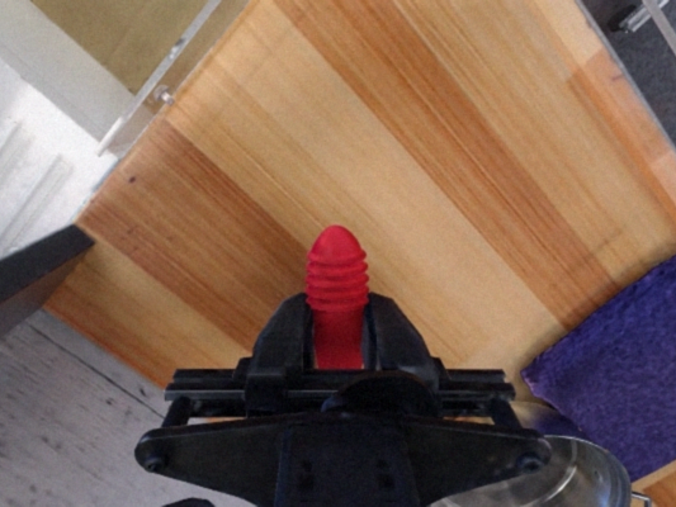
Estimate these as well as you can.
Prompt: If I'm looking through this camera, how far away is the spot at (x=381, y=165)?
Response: 16.6 cm

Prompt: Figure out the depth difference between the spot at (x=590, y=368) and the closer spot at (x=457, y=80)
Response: 4.2 cm

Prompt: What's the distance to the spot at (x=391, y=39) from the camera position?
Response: 14.9 cm

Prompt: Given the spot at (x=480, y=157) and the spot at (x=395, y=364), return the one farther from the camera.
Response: the spot at (x=480, y=157)

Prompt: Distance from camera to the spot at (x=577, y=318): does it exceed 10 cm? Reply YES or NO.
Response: YES

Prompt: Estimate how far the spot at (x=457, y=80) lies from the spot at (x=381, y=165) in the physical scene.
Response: 4.3 cm

